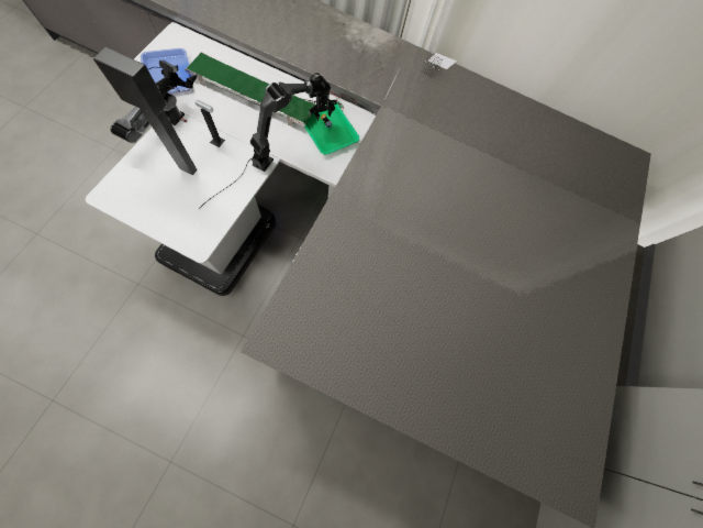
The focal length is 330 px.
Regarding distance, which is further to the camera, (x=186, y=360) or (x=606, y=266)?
(x=186, y=360)

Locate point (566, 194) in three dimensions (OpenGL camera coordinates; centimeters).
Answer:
(118.4, 38.4, -179.4)

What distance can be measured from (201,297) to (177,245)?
2.478 feet

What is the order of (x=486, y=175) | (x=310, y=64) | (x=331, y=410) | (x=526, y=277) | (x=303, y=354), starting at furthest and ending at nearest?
(x=331, y=410), (x=310, y=64), (x=486, y=175), (x=526, y=277), (x=303, y=354)

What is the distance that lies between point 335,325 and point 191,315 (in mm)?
1254

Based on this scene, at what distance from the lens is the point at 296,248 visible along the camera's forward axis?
94.83 inches

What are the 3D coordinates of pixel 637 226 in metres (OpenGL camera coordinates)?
(1.563, 0.207, -1.778)

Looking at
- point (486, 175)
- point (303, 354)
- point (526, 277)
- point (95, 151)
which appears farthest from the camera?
point (95, 151)

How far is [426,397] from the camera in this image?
1.367 m

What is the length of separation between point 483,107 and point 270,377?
2.125 metres

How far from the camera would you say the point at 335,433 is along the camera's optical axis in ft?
6.689

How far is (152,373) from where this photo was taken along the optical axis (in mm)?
2039

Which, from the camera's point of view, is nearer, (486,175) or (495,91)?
(486,175)

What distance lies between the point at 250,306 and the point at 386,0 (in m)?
2.087

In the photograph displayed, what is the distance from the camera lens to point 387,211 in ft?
5.360

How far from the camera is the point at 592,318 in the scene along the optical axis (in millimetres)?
1570

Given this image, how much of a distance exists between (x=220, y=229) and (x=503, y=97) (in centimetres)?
182.2

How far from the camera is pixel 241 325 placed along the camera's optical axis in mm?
2190

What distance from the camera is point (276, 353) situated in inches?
53.45

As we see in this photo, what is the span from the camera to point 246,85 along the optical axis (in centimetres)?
182.8

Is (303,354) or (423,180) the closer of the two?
(303,354)

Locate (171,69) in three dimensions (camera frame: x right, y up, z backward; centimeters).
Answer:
(-86.9, 93.8, -157.5)

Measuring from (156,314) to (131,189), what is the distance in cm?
89.8
